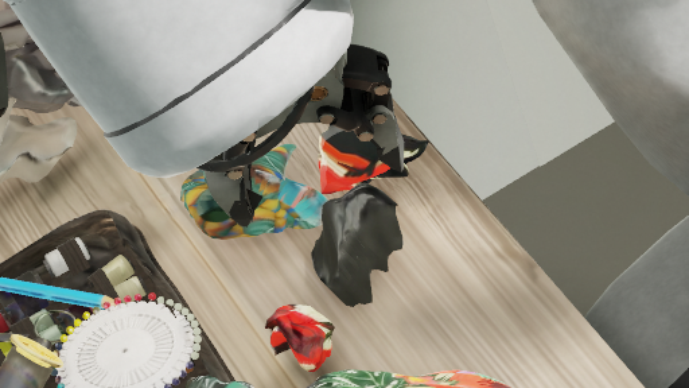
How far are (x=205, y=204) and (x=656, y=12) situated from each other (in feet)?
1.09

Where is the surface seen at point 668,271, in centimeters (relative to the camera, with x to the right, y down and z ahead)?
(23.5, 5.6, 198.8)

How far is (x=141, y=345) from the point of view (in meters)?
1.50

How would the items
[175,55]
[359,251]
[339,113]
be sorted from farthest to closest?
[359,251] > [339,113] > [175,55]

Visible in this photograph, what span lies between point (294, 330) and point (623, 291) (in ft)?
1.88

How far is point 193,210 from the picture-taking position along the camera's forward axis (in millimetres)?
1577

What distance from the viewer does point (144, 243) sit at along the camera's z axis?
5.184 feet

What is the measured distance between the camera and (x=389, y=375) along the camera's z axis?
145.1 cm

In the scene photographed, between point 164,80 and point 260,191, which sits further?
point 260,191

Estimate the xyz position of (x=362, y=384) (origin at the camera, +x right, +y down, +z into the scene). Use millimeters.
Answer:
(10, 101, 1454)

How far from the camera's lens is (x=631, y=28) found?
137.5 centimetres

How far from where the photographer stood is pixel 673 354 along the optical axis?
6.321 ft

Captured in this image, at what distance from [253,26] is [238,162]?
0.42m

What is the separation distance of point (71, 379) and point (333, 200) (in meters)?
0.17

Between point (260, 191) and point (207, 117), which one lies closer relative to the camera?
point (207, 117)

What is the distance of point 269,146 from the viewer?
135.3 centimetres

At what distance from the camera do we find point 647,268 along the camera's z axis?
2.00m
